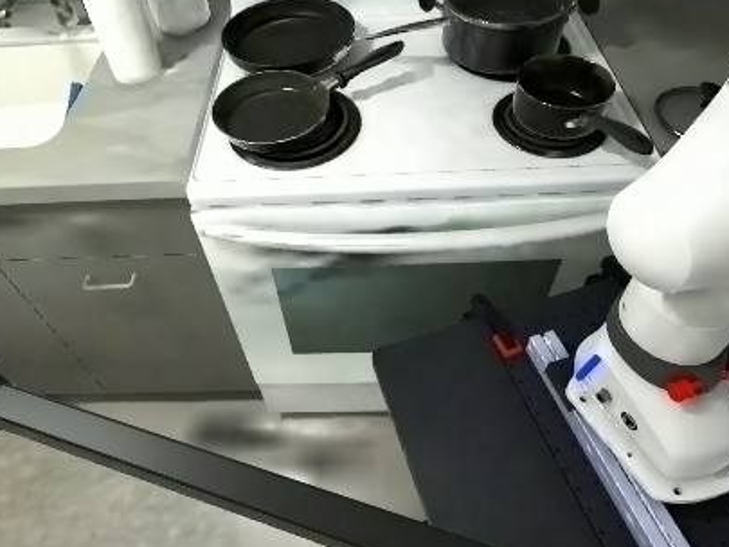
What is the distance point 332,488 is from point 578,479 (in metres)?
0.88

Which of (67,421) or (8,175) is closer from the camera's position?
(67,421)

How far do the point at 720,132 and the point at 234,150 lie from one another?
70.7cm

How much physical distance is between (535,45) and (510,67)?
55mm

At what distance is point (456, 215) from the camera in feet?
2.94

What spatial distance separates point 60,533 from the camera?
1449 mm

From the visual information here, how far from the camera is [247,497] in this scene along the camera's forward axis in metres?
0.27

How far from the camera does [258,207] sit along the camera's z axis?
0.88m

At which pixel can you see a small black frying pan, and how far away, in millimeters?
(243, 114), 955 millimeters

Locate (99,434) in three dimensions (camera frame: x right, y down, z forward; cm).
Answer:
(-13.4, 7.8, 28.3)

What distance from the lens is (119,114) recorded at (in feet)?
3.23

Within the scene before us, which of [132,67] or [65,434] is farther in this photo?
[132,67]

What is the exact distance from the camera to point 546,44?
96.2cm

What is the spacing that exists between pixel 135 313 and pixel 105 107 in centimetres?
46.0

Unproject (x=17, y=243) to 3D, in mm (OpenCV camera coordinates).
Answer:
(-659, -63, 1011)

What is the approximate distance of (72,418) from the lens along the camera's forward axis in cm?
28.8

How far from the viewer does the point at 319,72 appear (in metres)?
1.05

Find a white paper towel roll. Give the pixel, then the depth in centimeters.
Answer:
(121, 0), 90.8 centimeters
